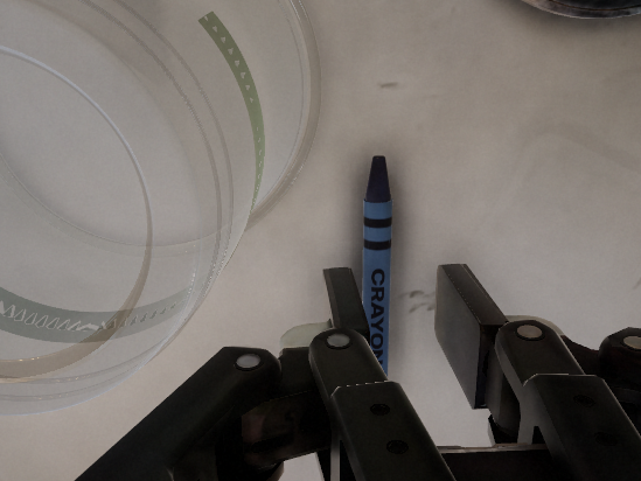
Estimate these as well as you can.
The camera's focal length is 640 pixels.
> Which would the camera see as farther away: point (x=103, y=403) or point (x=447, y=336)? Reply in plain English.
That's point (x=103, y=403).
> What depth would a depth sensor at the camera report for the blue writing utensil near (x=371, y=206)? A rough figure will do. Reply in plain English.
It's 18 centimeters away.
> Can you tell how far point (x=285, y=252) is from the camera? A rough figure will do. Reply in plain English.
Around 19 centimeters.
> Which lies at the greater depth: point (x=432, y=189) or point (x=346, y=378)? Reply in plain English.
Probably point (x=432, y=189).
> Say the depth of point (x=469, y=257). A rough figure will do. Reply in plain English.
I'd estimate 20 centimeters.
